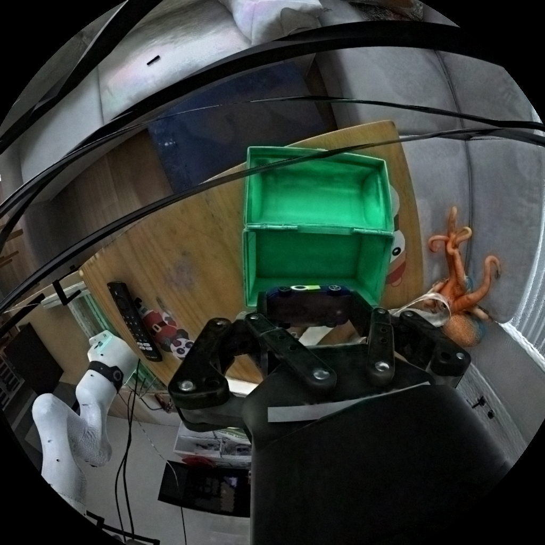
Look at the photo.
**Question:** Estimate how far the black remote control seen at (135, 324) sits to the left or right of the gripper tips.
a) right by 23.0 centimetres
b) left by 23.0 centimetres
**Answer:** b)

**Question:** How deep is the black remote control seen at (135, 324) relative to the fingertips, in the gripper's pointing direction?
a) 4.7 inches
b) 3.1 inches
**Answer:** b)

